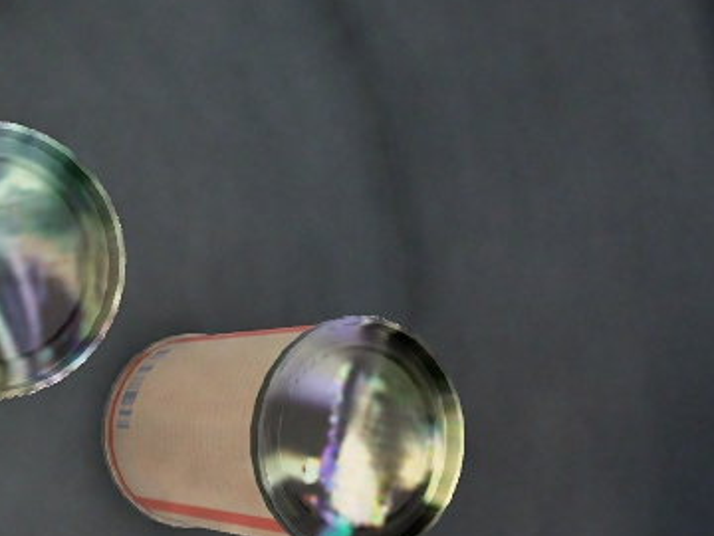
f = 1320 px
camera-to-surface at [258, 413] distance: 26.5 cm
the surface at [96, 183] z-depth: 25.1 cm
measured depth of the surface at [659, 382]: 32.5 cm
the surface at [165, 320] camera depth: 35.0 cm
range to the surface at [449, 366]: 37.8 cm
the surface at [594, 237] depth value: 34.0 cm
